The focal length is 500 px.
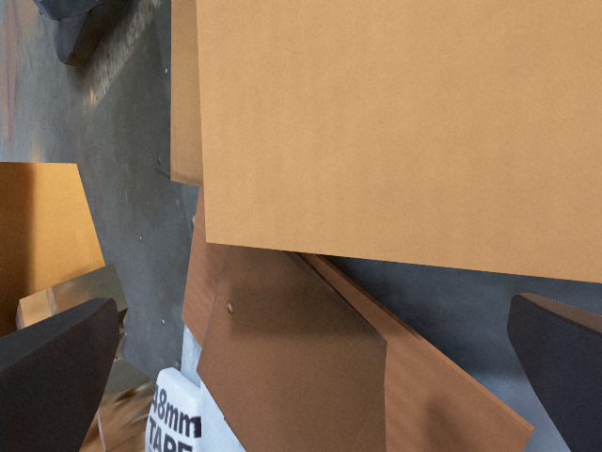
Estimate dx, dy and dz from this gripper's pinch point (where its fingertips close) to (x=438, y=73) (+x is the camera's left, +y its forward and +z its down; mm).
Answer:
(-35, 29, -63)

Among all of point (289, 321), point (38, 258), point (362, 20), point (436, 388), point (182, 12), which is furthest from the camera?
point (38, 258)

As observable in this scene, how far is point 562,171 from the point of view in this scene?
0.12 m

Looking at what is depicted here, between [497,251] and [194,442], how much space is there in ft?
1.04

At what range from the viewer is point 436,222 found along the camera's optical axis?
14.4 centimetres

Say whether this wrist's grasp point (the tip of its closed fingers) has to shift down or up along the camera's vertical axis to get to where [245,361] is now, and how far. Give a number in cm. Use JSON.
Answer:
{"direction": "down", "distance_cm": 5.6}

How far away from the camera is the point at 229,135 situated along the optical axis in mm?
191

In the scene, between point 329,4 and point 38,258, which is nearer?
point 329,4

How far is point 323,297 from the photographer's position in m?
0.23

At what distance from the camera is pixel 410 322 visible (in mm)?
215

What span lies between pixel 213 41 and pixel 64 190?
0.53 m

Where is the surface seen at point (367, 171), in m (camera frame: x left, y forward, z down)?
(-0.021, 0.156, -0.017)

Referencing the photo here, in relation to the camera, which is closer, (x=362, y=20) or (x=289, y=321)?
(x=362, y=20)

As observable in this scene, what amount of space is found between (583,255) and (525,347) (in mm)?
34

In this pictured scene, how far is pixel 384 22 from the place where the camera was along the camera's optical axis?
0.485 ft

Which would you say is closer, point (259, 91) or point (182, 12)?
point (259, 91)

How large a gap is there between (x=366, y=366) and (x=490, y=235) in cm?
9.5

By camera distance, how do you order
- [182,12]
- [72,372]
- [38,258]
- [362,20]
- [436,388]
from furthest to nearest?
1. [38,258]
2. [182,12]
3. [436,388]
4. [362,20]
5. [72,372]

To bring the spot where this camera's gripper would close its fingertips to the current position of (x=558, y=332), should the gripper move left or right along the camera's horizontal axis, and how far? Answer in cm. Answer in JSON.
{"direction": "right", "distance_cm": 4.5}

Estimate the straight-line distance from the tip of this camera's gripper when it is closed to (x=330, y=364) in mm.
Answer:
124

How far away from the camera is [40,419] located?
0.08 m

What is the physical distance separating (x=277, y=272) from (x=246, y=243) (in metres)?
0.07

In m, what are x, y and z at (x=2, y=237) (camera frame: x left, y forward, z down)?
(0.340, 0.568, 0.013)

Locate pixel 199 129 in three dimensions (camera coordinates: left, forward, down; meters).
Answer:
(0.044, 0.216, -0.042)

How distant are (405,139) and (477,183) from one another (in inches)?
0.97

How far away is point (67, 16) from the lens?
52.0 centimetres

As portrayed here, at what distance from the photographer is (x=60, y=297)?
0.49m
